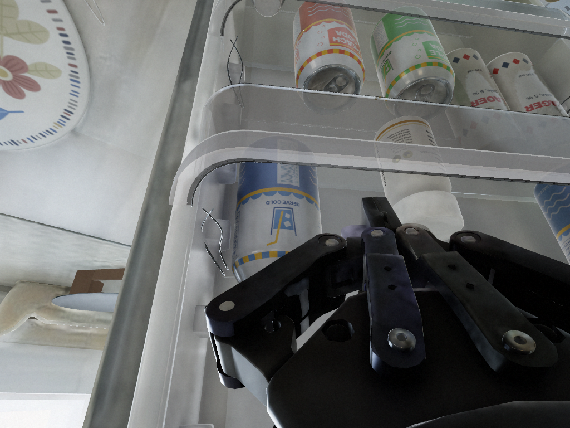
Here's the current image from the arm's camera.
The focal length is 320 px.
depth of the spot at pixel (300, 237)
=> 8.2 inches
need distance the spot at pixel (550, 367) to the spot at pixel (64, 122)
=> 79.9 inches
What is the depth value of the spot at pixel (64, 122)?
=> 64.4 inches
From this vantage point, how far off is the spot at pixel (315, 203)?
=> 9.3 inches
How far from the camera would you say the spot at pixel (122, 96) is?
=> 59.5 inches
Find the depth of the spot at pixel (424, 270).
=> 3.9 inches
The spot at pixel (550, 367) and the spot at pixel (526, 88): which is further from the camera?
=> the spot at pixel (526, 88)
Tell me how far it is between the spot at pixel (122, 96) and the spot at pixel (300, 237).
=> 63.9 inches
